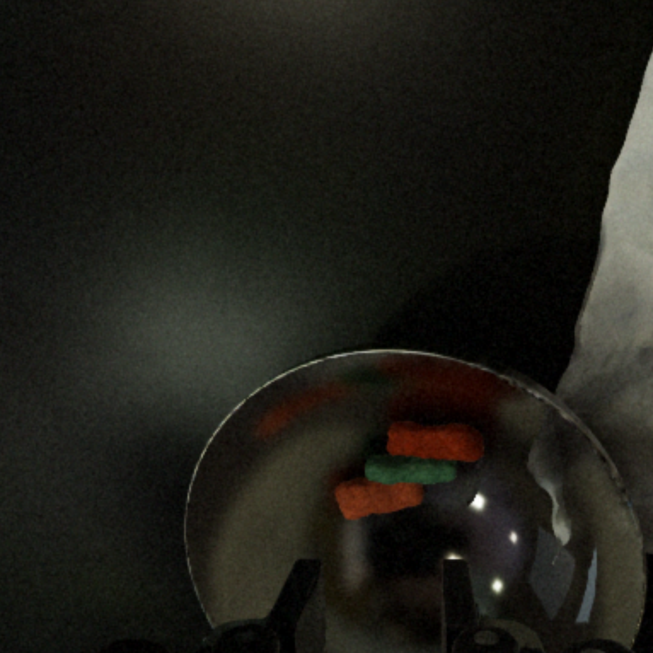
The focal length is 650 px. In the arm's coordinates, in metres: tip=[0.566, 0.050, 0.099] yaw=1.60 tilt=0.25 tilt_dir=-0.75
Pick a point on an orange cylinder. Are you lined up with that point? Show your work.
Orange cylinder: pixel (357, 500)
Where the gripper would land: (424, 482)
Error right in the picture ≈ -0.021 m
Error up in the picture ≈ -0.002 m
Picture right, in the arm's axes = (cos(yaw), sin(yaw)) = (cos(1.60), sin(1.60)) = (-0.029, 1.000)
Picture up, in the arm's axes = (-sin(yaw), cos(yaw)) = (-1.000, -0.029)
Move = error right × picture right + error up × picture up = -0.021 × (-0.029, 1.000) + (-0.002) × (-1.000, -0.029) = (0.003, -0.021) m
New position = tip + move = (0.566, 0.050) + (0.003, -0.021) = (0.569, 0.029) m
Length of the move = √(0.003² + (-0.021)²) = 0.021 m
Lined up (within 0.02 m)? 0.021 ≥ 0.02, so no
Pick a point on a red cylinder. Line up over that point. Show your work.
Red cylinder: pixel (466, 444)
Where the gripper would land: (424, 482)
Error right in the picture ≈ 0.015 m
Error up in the picture ≈ 0.019 m
Picture right, in the arm's axes = (cos(yaw), sin(yaw)) = (cos(1.60), sin(1.60)) = (-0.029, 1.000)
Picture up, in the arm's axes = (-sin(yaw), cos(yaw)) = (-1.000, -0.029)
Move = error right × picture right + error up × picture up = 0.015 × (-0.029, 1.000) + 0.019 × (-1.000, -0.029) = (-0.019, 0.014) m
New position = tip + move = (0.566, 0.050) + (-0.019, 0.014) = (0.547, 0.064) m
Length of the move = √((-0.019)² + 0.014²) = 0.024 m
Lined up before moving (within 0.02 m)? 0.024 ≥ 0.02, so no
